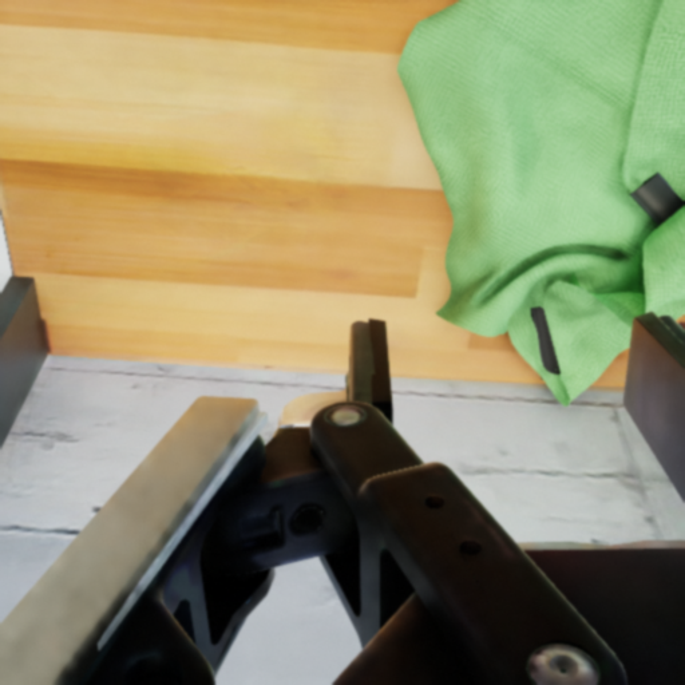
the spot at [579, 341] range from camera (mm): 409
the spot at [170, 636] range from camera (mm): 84
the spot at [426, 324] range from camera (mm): 418
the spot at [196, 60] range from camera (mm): 342
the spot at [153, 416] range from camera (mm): 402
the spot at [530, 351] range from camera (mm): 416
